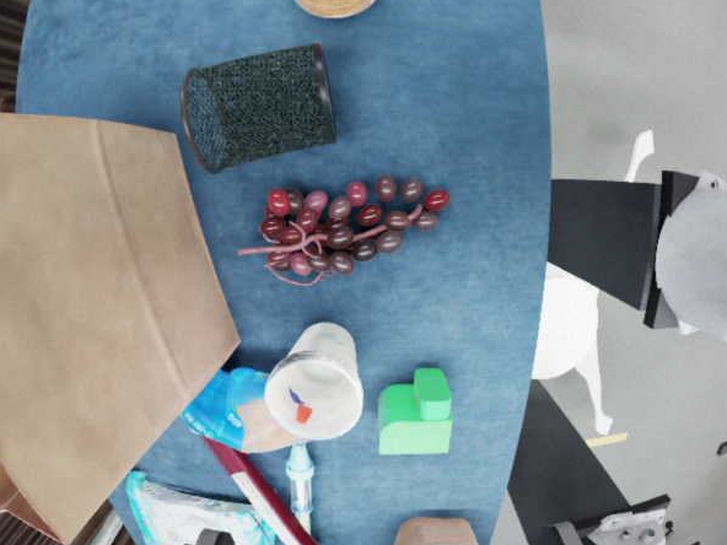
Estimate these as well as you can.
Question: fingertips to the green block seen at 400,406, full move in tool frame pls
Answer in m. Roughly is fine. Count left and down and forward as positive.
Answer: [-0.02, 0.10, 0.21]

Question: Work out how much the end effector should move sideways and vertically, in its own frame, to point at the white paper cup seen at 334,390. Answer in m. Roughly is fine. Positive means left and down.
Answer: [0.04, 0.09]

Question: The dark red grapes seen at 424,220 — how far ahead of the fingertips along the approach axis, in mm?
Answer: 235

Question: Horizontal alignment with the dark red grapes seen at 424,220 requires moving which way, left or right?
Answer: right

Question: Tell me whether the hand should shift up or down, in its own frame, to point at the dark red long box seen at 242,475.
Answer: down

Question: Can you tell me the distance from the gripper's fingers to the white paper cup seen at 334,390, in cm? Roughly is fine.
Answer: 24

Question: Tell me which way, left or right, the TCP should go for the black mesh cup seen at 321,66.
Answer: left

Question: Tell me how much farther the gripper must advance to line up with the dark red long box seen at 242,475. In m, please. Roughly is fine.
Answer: 0.22

